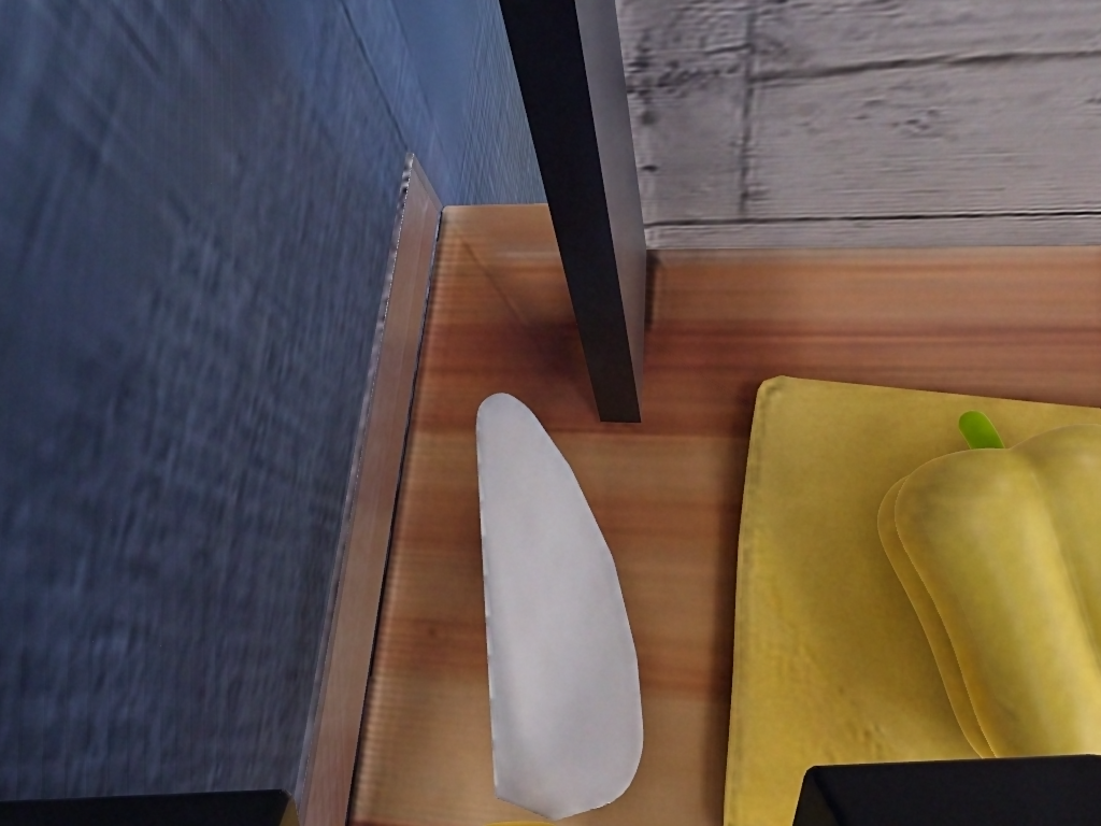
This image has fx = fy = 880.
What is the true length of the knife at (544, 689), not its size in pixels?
approx. 6 centimeters
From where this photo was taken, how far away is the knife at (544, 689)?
approx. 15 centimeters
